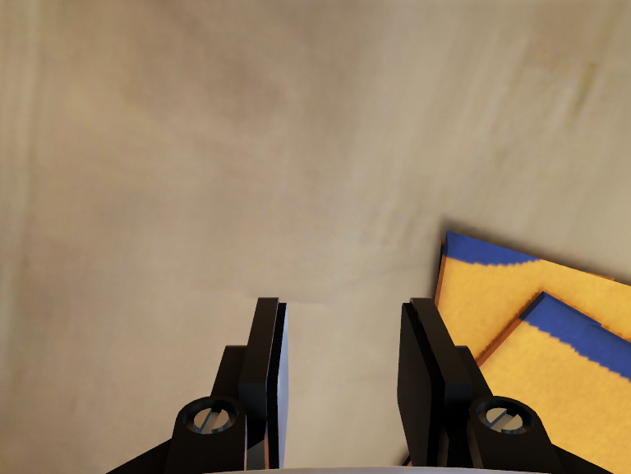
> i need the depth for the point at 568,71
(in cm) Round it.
20 cm.
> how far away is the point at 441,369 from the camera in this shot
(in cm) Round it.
10 cm.
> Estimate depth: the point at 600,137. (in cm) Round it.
21 cm.
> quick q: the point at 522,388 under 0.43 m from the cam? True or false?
True.
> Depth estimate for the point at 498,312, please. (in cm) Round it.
22 cm.
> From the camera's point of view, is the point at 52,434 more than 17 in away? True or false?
False.
